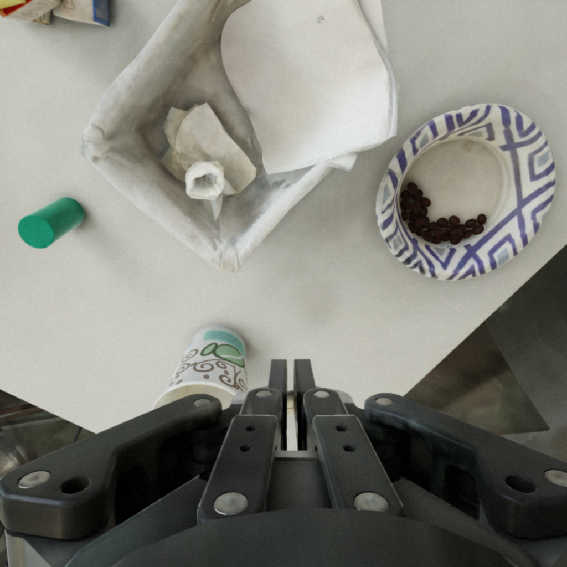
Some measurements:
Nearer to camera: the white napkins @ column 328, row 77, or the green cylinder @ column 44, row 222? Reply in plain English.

In this photo, of the white napkins @ column 328, row 77 and the green cylinder @ column 44, row 222, the one closer to the camera is the white napkins.

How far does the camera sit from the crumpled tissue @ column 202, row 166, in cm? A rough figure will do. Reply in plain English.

Along the camera's viewing axis, the crumpled tissue @ column 202, row 166 is 30 centimeters out.

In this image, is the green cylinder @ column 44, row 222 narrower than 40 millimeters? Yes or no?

Yes.

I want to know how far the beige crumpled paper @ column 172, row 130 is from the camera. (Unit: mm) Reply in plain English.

In camera coordinates, the beige crumpled paper @ column 172, row 130 has a depth of 330 millimeters.

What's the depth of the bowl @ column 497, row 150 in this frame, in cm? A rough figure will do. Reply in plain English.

The camera is separated from the bowl @ column 497, row 150 by 37 centimeters.

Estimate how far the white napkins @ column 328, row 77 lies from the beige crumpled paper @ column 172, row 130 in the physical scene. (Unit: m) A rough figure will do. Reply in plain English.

The 3D distance between the beige crumpled paper @ column 172, row 130 and the white napkins @ column 328, row 77 comes to 0.13 meters.

